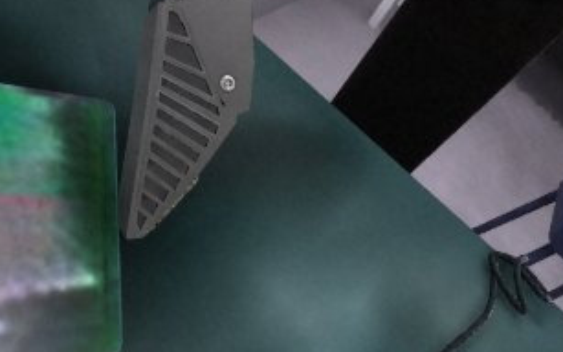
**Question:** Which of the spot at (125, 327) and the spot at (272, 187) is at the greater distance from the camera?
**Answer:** It would be the spot at (272, 187).

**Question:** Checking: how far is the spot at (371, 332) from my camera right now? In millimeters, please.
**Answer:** It's roughly 210 millimetres from the lens.

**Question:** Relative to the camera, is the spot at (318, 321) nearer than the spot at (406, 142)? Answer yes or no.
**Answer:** yes

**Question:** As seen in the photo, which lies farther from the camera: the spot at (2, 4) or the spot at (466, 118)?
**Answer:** the spot at (466, 118)

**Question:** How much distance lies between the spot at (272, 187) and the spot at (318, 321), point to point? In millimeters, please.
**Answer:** Just about 69 millimetres.

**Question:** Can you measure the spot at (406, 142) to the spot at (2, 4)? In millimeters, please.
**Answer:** They're about 468 millimetres apart.

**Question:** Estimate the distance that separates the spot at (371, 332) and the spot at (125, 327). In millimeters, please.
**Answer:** They're about 106 millimetres apart.

